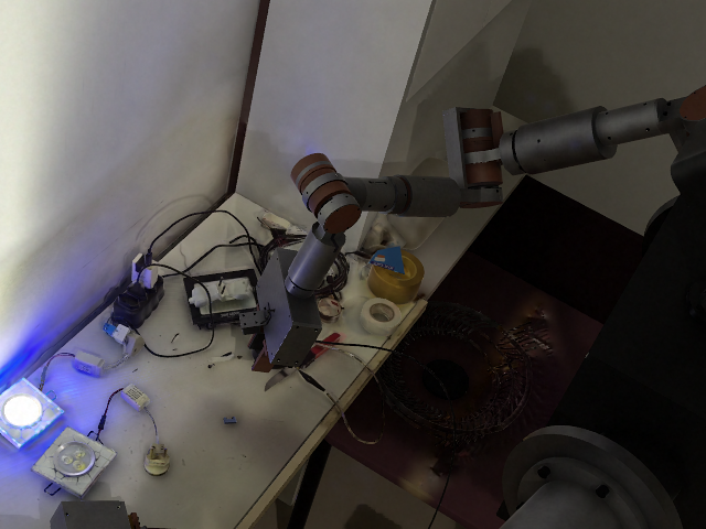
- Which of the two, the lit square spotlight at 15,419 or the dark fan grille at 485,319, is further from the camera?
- the dark fan grille
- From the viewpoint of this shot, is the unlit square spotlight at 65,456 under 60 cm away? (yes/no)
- no
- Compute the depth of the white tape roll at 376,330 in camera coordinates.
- around 177 cm
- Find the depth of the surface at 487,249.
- around 235 cm
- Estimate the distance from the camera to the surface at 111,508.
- around 136 cm
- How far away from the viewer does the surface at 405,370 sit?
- around 209 cm
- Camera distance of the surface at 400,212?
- around 151 cm
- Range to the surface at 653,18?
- around 234 cm
